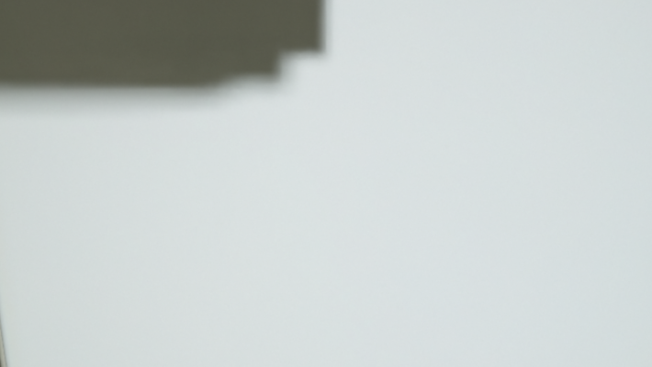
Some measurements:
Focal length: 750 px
The spot at pixel (618,209) has a depth from the camera of 22.0 centimeters.
The spot at pixel (499,47) has a depth from the camera of 20.2 centimeters.
The spot at pixel (76,177) has a depth from the camera of 21.6 centimeters.
